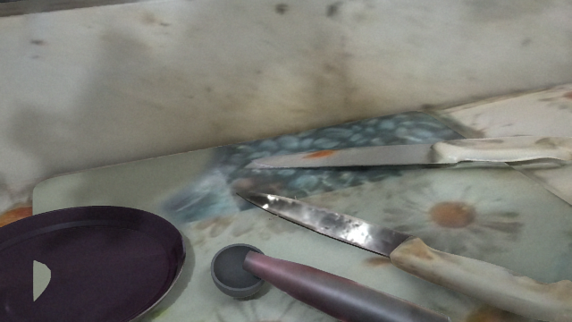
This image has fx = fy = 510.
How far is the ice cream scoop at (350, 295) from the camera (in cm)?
35.4
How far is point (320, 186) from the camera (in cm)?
48.3
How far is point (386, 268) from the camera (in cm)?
39.6
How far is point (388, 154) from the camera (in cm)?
51.6
